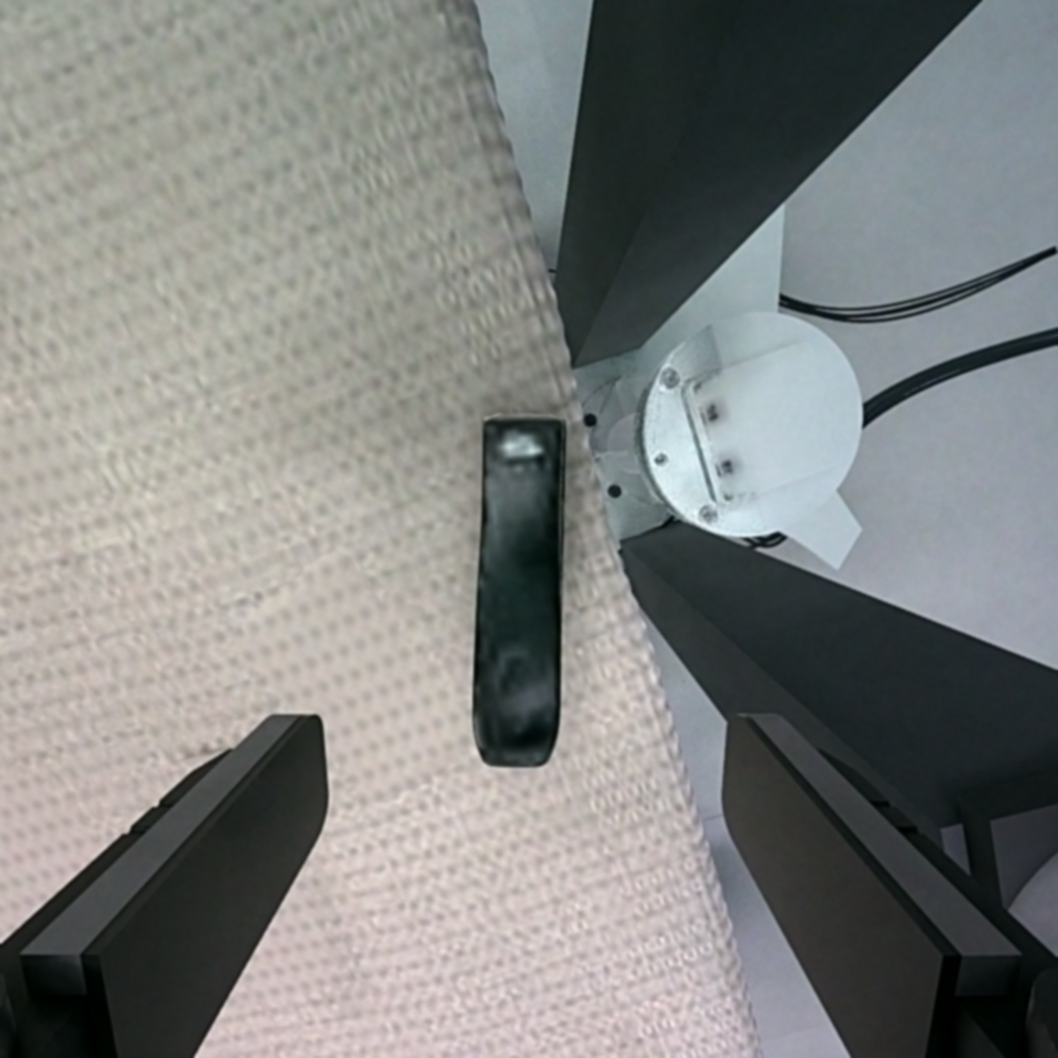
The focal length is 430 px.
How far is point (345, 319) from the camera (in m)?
0.159
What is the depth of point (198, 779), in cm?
6.0
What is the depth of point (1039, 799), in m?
0.182
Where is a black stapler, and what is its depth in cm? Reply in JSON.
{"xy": [534, 709], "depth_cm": 13.1}
